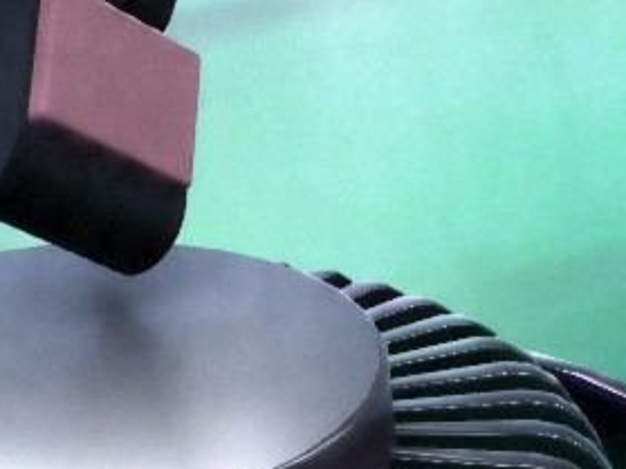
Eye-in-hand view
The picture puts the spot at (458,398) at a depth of 22.0cm.
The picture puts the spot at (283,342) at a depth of 21.5cm.
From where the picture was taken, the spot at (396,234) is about 38.3cm away.
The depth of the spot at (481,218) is 38.9cm.
